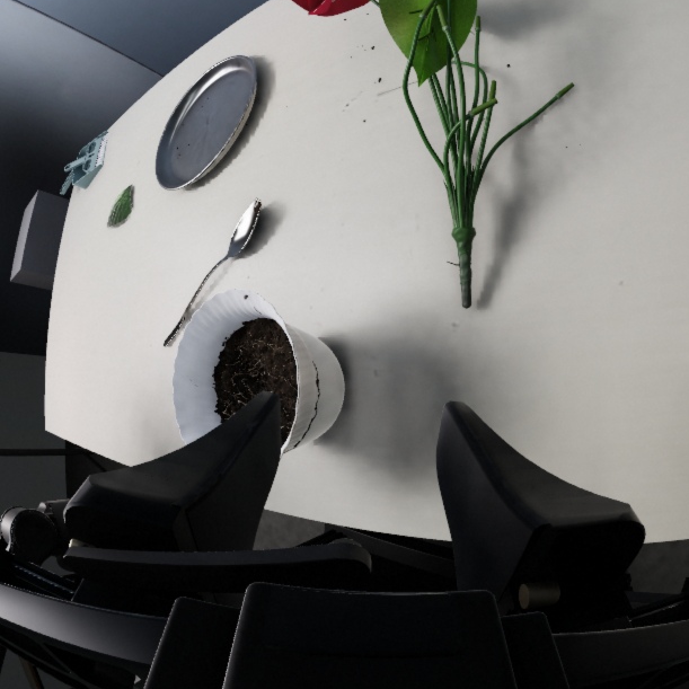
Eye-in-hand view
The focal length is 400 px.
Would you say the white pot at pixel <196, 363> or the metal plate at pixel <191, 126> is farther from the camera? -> The metal plate
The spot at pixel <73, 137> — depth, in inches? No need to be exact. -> 39in
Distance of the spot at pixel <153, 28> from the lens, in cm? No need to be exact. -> 75cm
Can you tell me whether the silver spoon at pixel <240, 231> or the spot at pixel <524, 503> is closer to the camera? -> The spot at pixel <524, 503>
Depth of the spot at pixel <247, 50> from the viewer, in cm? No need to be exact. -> 44cm
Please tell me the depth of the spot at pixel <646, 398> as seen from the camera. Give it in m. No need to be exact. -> 0.18m
